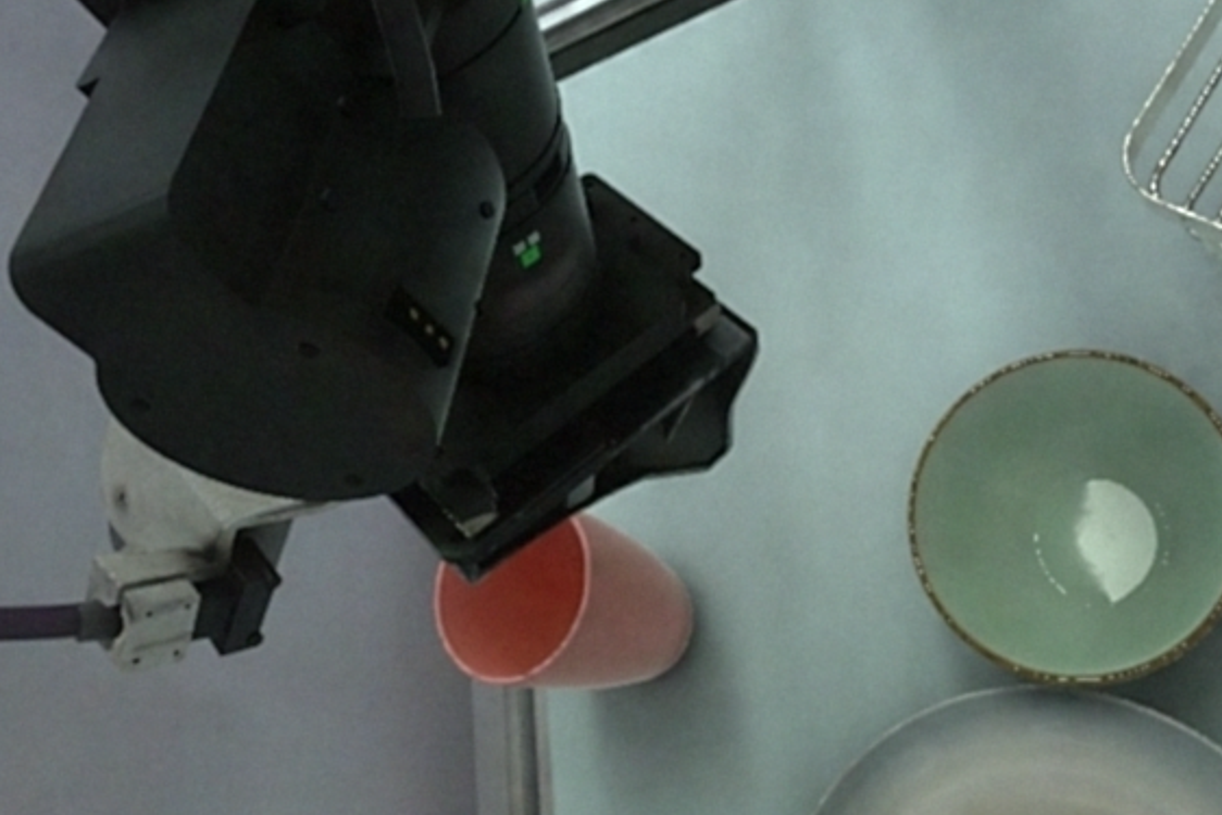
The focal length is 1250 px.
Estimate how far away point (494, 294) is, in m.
0.281
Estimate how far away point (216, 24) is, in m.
0.199
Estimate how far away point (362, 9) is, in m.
0.224
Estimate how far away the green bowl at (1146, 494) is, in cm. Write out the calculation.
Physical span: about 12.1 cm
Edge pixels: (1080, 350), (1080, 686)
Span in the image = 686 - 350 = 336 px
Distance from the camera = focal length * physical span / span in the image = 1250 * 12.1 / 336 = 45.0 cm
